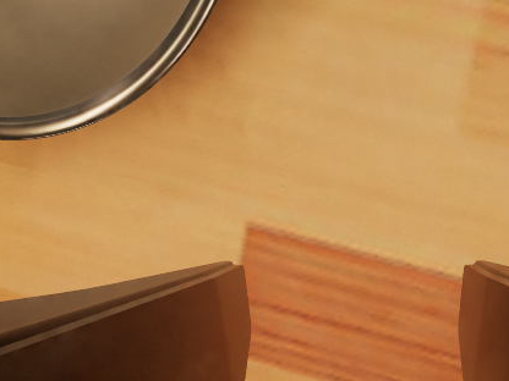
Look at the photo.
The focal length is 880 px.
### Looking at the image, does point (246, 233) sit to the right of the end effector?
no

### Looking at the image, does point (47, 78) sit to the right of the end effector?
no

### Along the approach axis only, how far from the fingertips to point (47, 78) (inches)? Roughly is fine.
3

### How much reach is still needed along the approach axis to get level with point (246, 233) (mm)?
65

